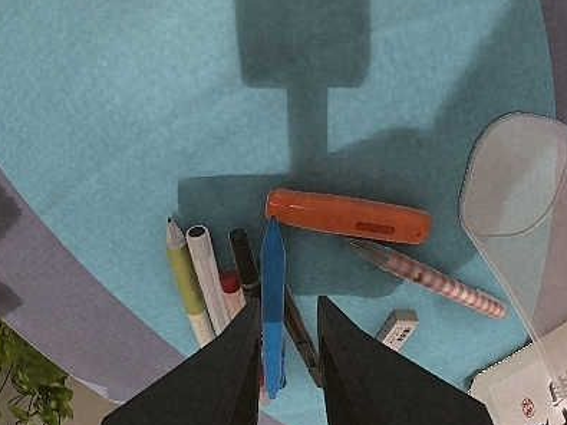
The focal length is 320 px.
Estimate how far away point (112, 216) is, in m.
0.136
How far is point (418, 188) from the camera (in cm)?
12.9
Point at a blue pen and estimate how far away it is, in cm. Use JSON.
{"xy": [273, 356], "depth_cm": 17.0}
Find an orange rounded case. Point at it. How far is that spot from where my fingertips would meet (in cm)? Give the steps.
Where the fingertips would meet: at (288, 310), depth ≈ 11.6 cm
Orange rounded case: at (329, 213), depth ≈ 12.2 cm
Ahead = object depth − fingertip depth = 12.2 − 11.6 = 0.6 cm
Right of the fingertips ≈ 1.6 cm
Down from the fingertips ≈ -3.6 cm
Distance = √(ahead² + right² + down²) = √(0.6² + 1.6² + (-3.6)²) = 4.0 cm
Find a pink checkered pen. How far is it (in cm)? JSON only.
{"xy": [451, 289], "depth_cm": 15.5}
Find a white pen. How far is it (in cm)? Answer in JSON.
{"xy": [208, 277], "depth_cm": 14.6}
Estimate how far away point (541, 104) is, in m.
0.100
